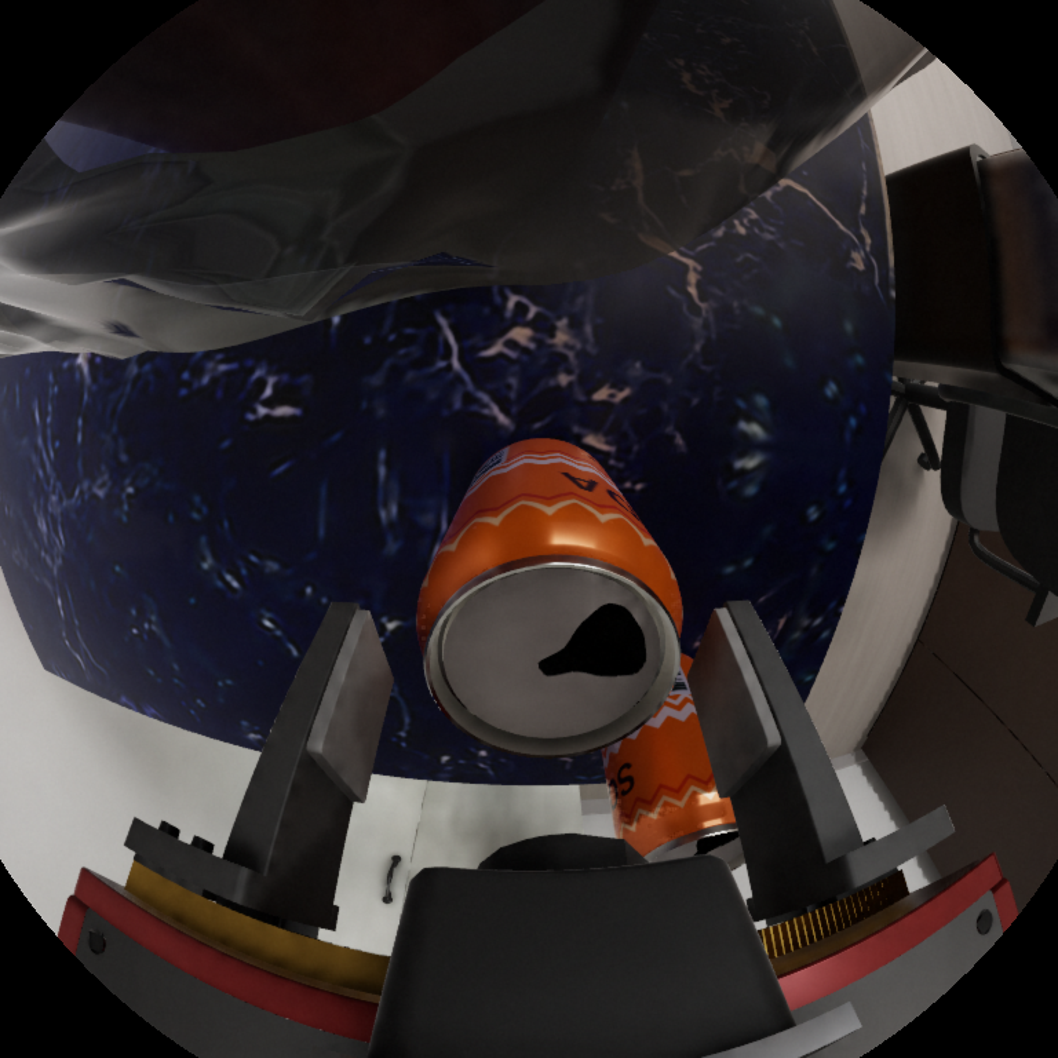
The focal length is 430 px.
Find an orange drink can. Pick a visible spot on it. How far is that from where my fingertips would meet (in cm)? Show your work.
Where the fingertips would meet: pixel (542, 651), depth ≈ 9.8 cm
Orange drink can: pixel (525, 590), depth ≈ 8.4 cm
Ahead = object depth − fingertip depth = 8.4 − 9.8 = -1.4 cm
Right of the fingertips ≈ -0.4 cm
Down from the fingertips ≈ -1.7 cm
Straight-line distance = √(ahead² + right² + down²) = √((-1.4)² + (-0.4)² + (-1.7)²) = 2.2 cm
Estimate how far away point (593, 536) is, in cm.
8.5
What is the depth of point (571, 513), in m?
0.088
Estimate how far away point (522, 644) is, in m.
0.088
